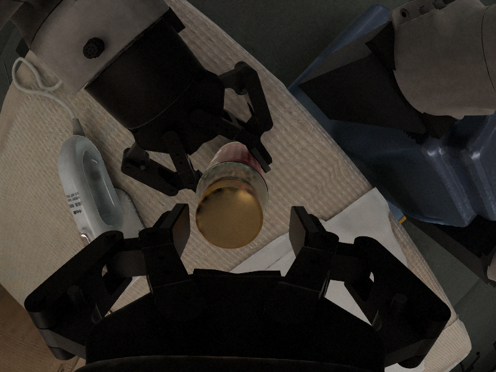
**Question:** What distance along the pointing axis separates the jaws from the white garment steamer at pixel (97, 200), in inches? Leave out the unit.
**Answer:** 5.1

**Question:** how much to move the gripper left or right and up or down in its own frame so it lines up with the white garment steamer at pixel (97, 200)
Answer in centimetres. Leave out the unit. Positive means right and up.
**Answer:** [-18.5, -3.6]

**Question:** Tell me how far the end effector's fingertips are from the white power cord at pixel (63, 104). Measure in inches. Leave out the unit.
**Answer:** 10.5

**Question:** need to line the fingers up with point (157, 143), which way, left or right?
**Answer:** left

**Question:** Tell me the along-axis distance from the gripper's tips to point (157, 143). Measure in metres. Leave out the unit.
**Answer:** 0.053

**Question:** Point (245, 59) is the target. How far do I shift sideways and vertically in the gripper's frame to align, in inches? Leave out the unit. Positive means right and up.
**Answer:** [0.2, 5.0]

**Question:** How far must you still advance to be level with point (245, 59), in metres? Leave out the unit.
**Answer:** 0.165

